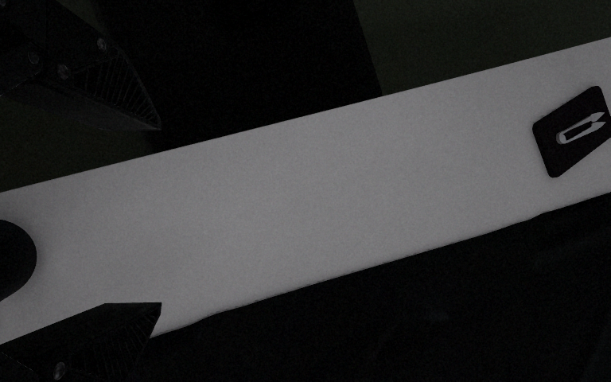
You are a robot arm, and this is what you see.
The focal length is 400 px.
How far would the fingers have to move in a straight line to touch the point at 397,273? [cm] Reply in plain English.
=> Distance from the claw tips to the point at 397,273 is estimated at 28.9 cm.
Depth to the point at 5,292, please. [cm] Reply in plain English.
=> The distance between the camera and the point at 5,292 comes out to 22.3 cm.
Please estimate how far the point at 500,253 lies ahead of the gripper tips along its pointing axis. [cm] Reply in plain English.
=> The axial distance from the jaws to the point at 500,253 is 31.8 cm.
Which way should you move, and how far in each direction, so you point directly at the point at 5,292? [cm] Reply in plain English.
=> To center the point at 5,292 on the tool axis, the gripper moves 9.4 cm left and 3.7 cm down.
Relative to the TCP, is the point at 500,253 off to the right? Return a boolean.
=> True
